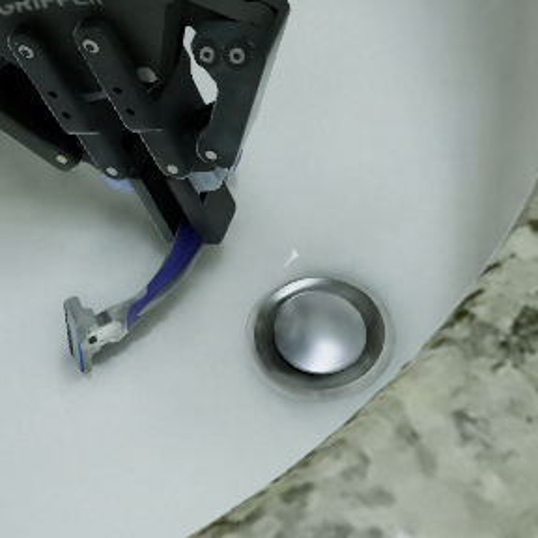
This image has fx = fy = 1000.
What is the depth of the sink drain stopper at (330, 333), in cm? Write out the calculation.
Physical size ~ 3.6 cm
Edge pixels: (272, 333), (365, 333)
Size in pixels = 365 - 272 = 93 px
Depth = focal length * physical size / size in pixels = 1000 * 3.6 / 93 = 38.7 cm
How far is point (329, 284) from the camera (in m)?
0.40
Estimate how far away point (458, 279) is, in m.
0.40
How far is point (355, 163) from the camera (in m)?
0.43
